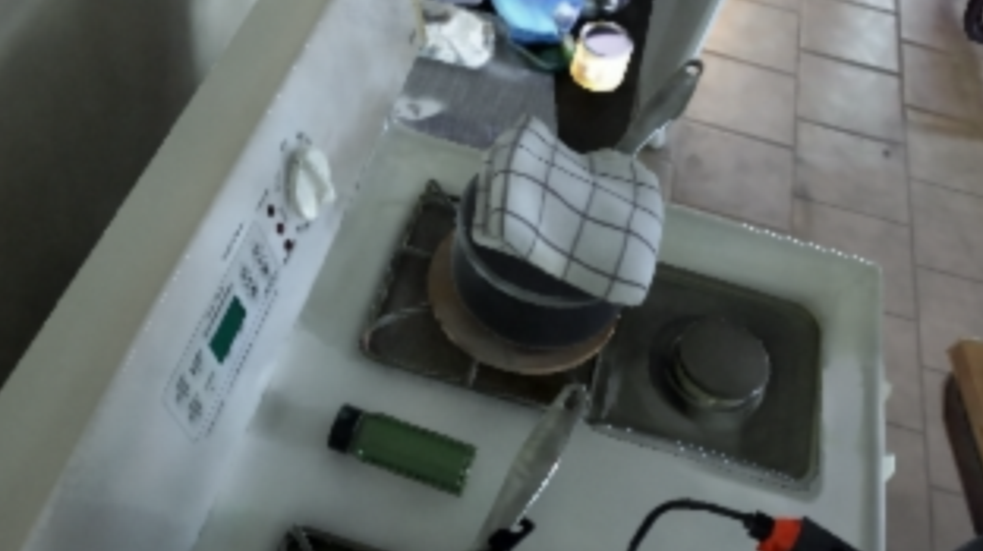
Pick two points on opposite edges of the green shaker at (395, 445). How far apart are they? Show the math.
Physical size ≈ 9.8 cm
Endpoints: (356, 431), (469, 472)
Size in the image = √((469 − 356)² + (472 − 431)²) = 120 px
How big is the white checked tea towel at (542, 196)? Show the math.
Physical size ≈ 15.7 cm
Endpoints: (479, 170), (658, 245)
Size in the image = √((658 − 479)² + (245 − 170)²) = 194 px
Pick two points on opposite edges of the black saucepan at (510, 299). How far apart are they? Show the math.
Physical size ≈ 13.7 cm
Endpoints: (450, 274), (594, 336)
Size in the image = √((594 − 450)² + (336 − 274)²) = 157 px
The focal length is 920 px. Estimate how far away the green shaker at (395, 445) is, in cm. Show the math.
Distance = focal length × physical size / size in the image = 920 × 9.8 / 120 = 75.1 cm
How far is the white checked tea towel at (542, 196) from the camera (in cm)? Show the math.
Distance = focal length × physical size / size in the image = 920 × 15.7 / 194 = 74.5 cm
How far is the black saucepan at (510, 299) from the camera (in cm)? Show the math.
Distance = focal length × physical size / size in the image = 920 × 13.7 / 157 = 80.3 cm
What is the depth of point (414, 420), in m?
0.821
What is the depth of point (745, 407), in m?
0.889
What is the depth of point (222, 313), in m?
0.593
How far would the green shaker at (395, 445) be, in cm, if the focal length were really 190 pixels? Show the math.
Distance = focal length × physical size / size in the image = 190 × 9.8 / 120 = 15.5 cm
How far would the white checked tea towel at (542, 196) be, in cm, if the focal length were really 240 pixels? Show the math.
Distance = focal length × physical size / size in the image = 240 × 15.7 / 194 = 19.4 cm
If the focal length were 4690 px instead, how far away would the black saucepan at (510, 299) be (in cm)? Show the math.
Distance = focal length × physical size / size in the image = 4690 × 13.7 / 157 = 409.3 cm
